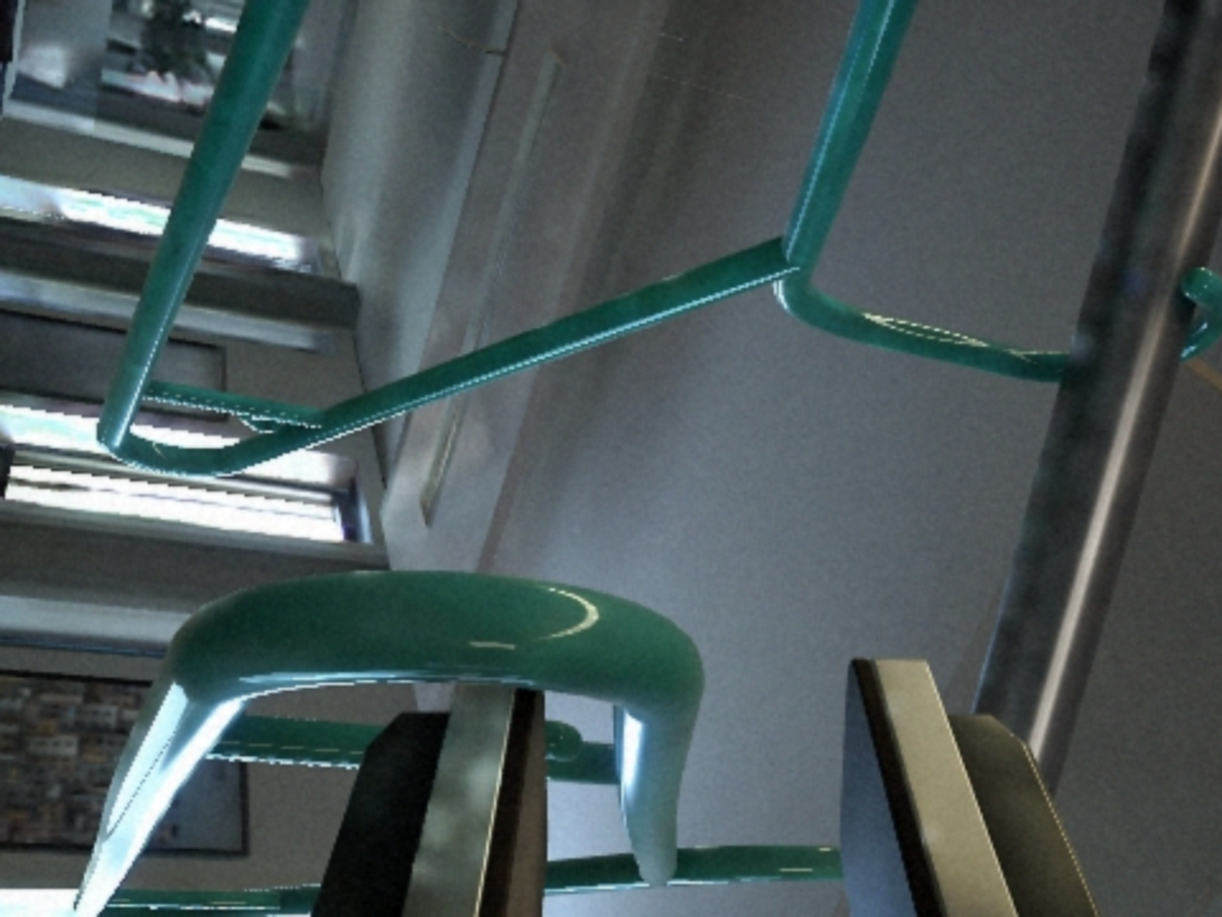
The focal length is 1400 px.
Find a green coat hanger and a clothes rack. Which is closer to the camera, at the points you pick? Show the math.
Green coat hanger: at (268, 635), depth ≈ 10.4 cm
Clothes rack: at (1075, 457), depth ≈ 32.8 cm
Compare the depths: 10.4 < 32.8
Closer: green coat hanger
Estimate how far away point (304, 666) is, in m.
0.104
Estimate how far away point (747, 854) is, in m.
0.304
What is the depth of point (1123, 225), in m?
0.322
